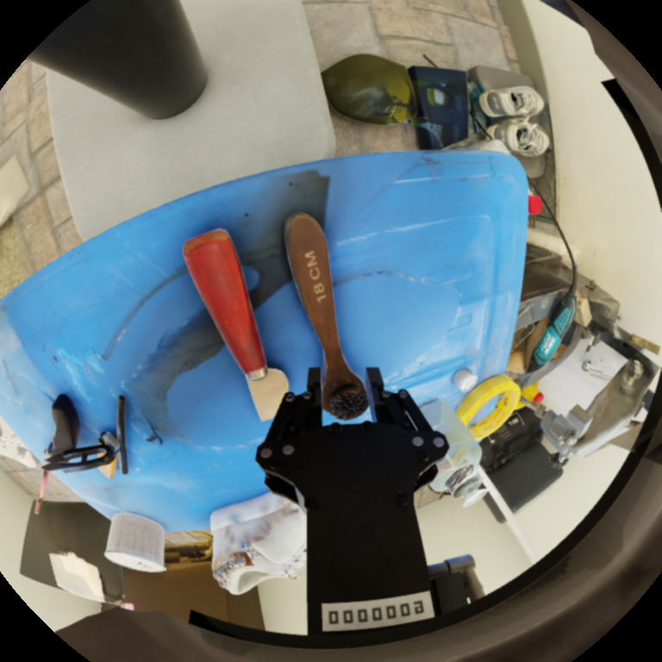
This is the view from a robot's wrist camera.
the dark navy box located at (446,112) rearward offset from the black thread snipper located at (73,467) (centimetres): 37
more distant of the dark wooden shoe brush located at (339,378) / the red handled knife located at (224,282): dark wooden shoe brush
measured depth of point (208,290) (centimetres): 15
camera-to-point (499,480) distance (centimetres): 88
